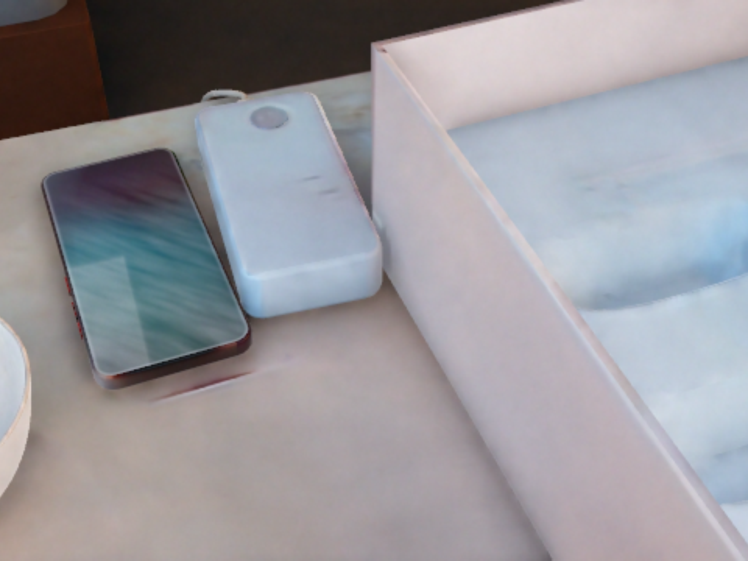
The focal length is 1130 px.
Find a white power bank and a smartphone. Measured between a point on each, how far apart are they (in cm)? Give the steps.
White power bank: pixel (273, 150), depth: about 60.4 cm
Smartphone: pixel (123, 279), depth: about 56.4 cm
Gap in the image plane: about 10.0 cm
Depth gap = 60.4 - 56.4 = 4.0 cm
Straight-line distance = sqrt(gap in the image plane^2 + depth gap^2) = sqrt(10.0^2 + 4.0^2) = 10.8 cm
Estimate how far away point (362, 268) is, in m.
0.546
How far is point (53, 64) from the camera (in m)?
1.707
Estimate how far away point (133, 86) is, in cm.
203.2
